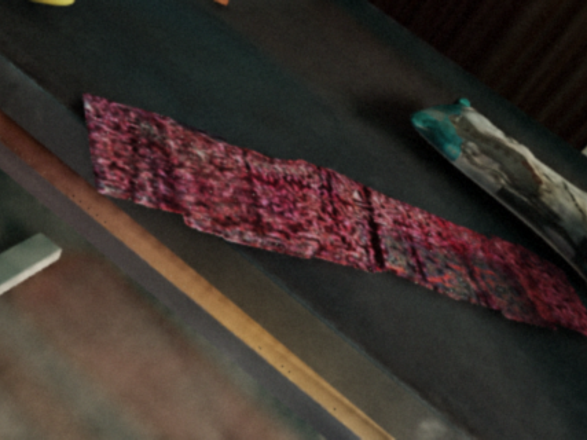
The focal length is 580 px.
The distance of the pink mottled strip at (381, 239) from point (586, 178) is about 530mm.
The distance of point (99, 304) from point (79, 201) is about 906mm.
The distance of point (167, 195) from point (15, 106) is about 116mm.
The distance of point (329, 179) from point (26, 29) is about 215mm.
